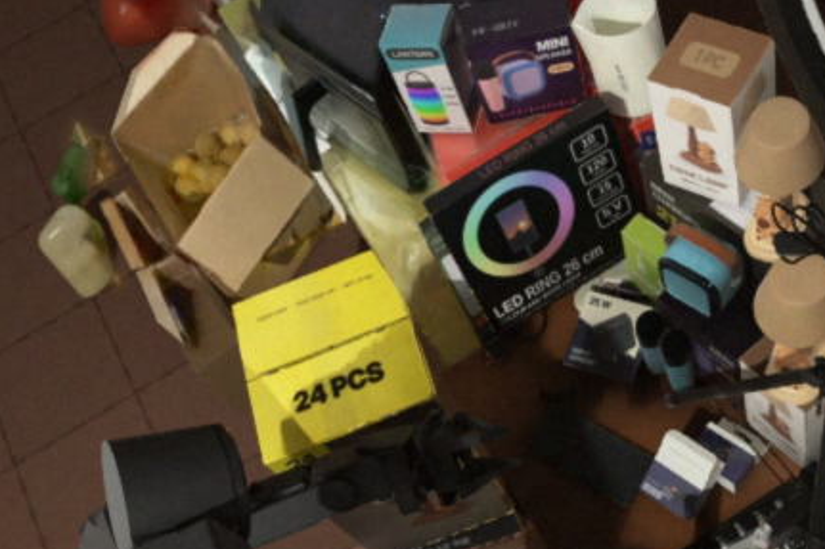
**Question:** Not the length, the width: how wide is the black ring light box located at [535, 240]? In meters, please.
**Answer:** 0.26 m

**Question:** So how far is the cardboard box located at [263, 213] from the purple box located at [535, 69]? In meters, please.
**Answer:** 1.21 m

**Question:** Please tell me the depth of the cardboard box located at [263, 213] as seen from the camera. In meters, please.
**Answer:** 2.42 m

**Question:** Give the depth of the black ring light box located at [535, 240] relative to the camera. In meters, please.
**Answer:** 1.45 m

